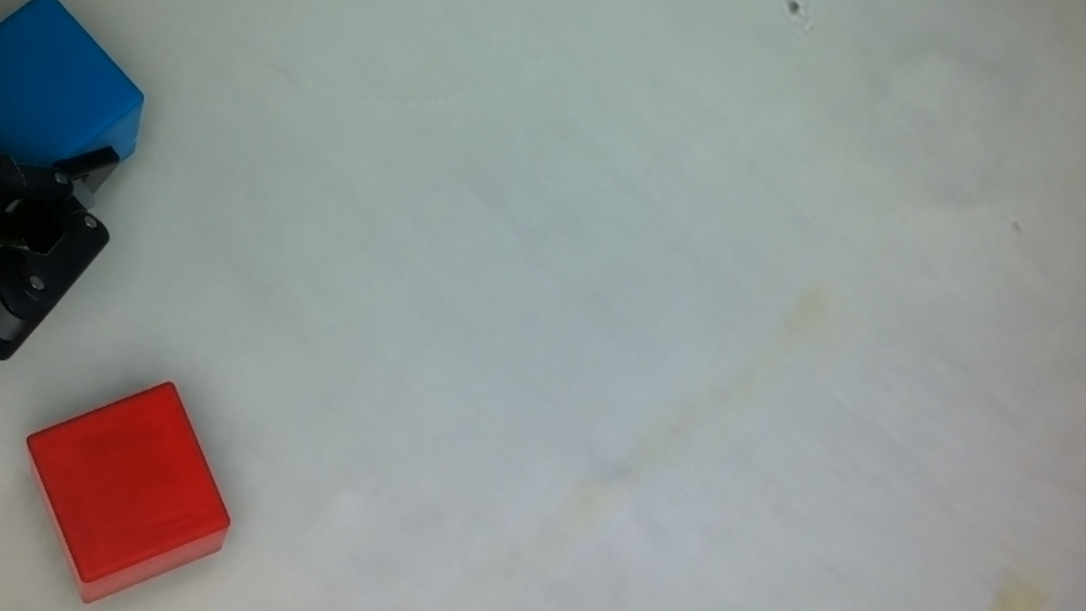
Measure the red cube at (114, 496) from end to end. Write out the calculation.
Actual size ≈ 5.3 cm
Edge pixels: (50, 522), (205, 460)
Size in pixels = √((205 − 50)² + (522 − 460)²) = 167 px
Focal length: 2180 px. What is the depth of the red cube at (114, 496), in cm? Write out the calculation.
Distance from the camera = focal length × actual size / size in pixels = 2180 × 5.3 / 167 = 69.2 cm
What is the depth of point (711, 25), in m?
0.80
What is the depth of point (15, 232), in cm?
68.9
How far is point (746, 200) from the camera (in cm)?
77.8
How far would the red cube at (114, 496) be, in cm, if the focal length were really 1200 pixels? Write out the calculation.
Distance from the camera = focal length × actual size / size in pixels = 1200 × 5.3 / 167 = 38.1 cm
